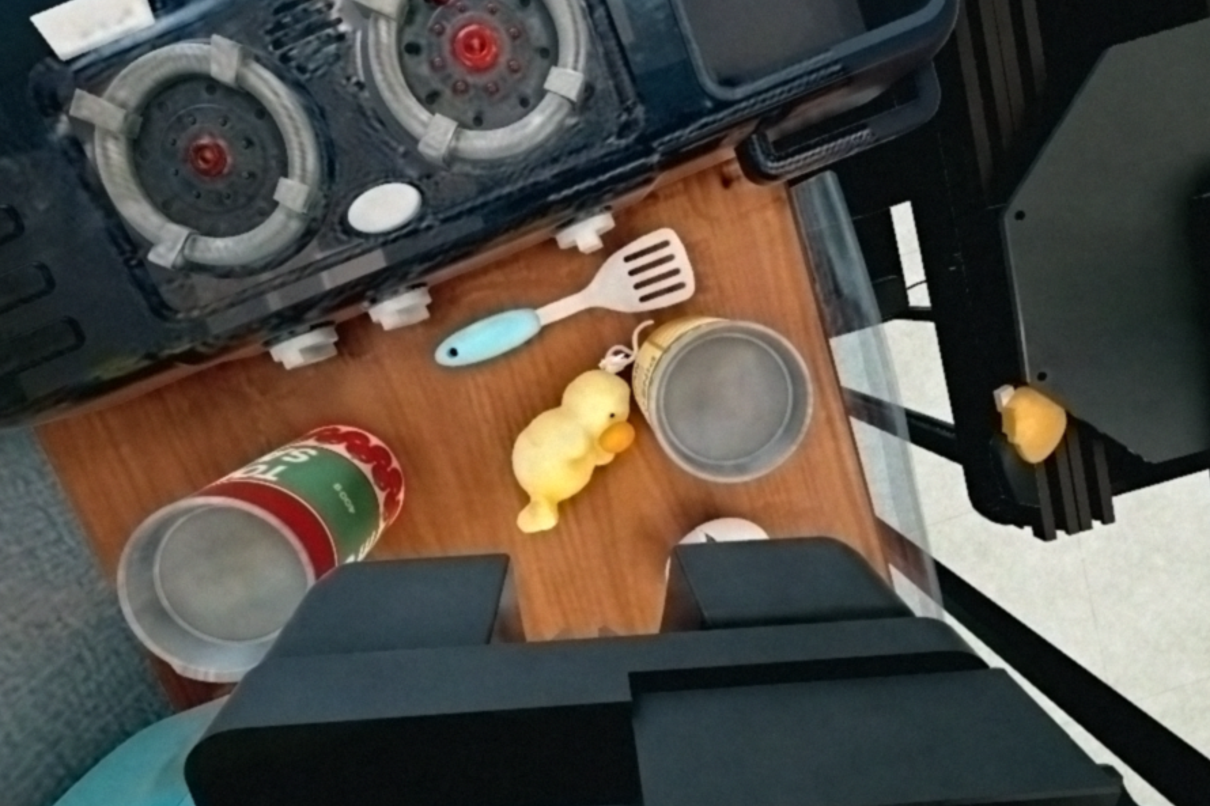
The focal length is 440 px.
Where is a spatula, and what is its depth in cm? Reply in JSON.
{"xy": [481, 344], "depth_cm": 21.4}
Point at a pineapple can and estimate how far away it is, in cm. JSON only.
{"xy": [753, 392], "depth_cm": 18.0}
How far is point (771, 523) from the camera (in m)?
0.24
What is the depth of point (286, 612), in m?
0.16
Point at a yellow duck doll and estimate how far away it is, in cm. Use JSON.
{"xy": [551, 450], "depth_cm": 19.1}
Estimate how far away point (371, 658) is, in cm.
3.4
